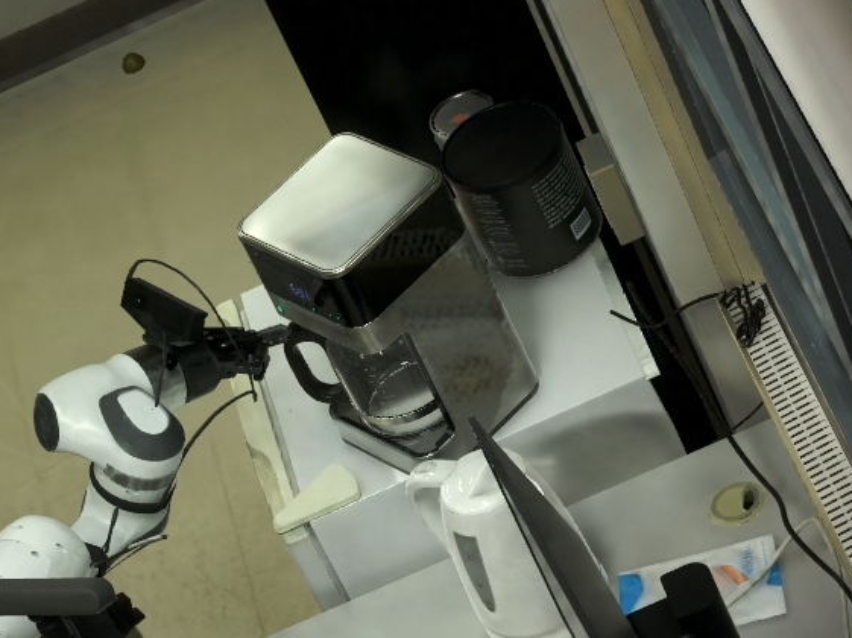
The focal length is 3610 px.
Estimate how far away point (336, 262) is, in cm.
419.9
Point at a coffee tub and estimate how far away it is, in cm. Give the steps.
Location: (568, 211)
Opposite edges: (478, 241), (590, 188)
Span in the image = √((590 - 478)² + (241 - 188)²) = 124 px
Physical span ≈ 15.7 cm
Distance from the camera = focal length × physical span / span in the image = 3610 × 15.7 / 124 = 457.1 cm
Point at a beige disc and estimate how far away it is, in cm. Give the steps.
Location: (726, 508)
Opposite edges: (707, 504), (763, 504)
Span in the image = 763 - 707 = 56 px
Physical span ≈ 7.1 cm
Distance from the camera = focal length × physical span / span in the image = 3610 × 7.1 / 56 = 457.7 cm
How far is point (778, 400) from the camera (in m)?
4.278
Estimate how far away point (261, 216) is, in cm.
431.5
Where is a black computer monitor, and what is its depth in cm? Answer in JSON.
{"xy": [556, 561], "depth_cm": 367.9}
